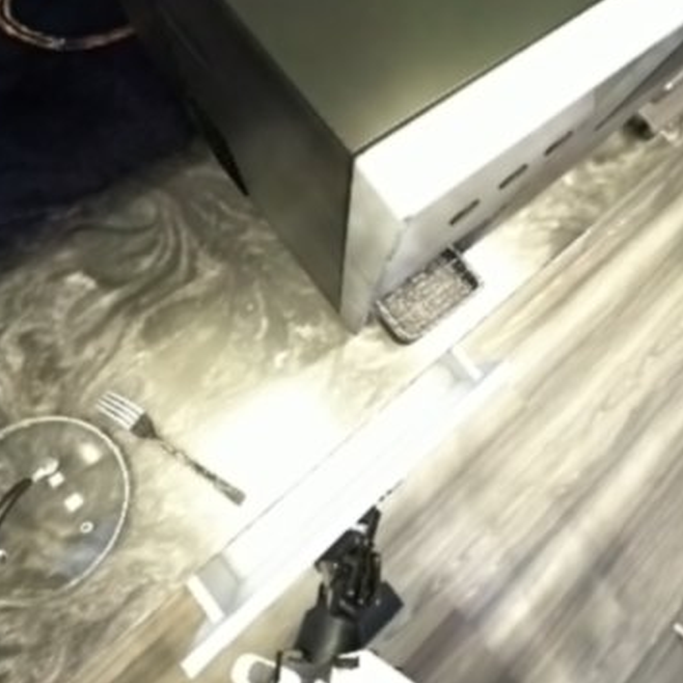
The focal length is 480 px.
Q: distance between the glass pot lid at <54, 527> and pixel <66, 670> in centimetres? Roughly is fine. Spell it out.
thirteen centimetres

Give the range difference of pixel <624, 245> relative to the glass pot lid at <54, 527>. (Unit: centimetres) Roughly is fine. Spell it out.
ninety-four centimetres

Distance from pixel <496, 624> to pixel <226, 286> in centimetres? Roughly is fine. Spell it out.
one hundred twenty-eight centimetres

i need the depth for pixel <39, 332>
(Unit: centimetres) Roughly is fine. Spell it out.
fifty-nine centimetres

